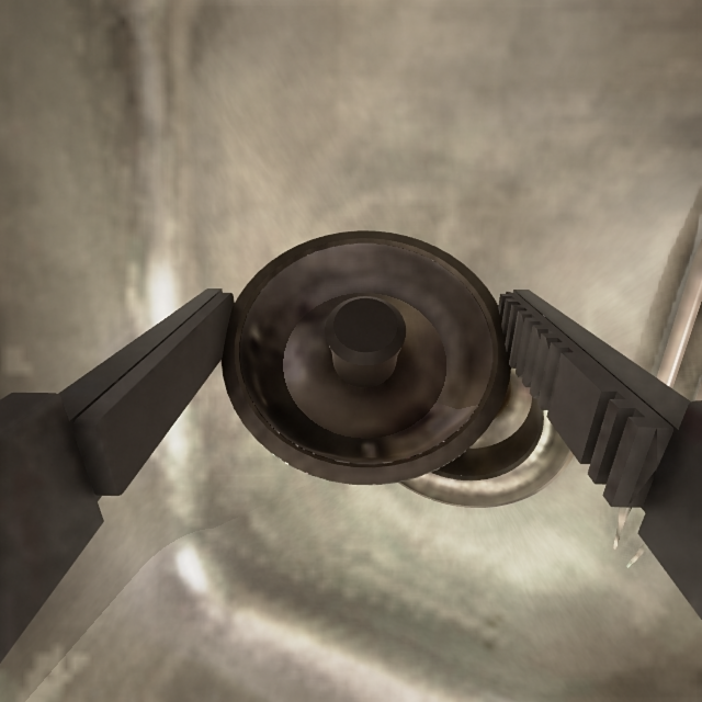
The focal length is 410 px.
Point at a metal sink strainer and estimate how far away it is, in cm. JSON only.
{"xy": [329, 310], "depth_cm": 10.8}
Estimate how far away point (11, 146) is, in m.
0.128
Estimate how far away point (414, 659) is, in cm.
23.7
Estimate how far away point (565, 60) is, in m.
0.119
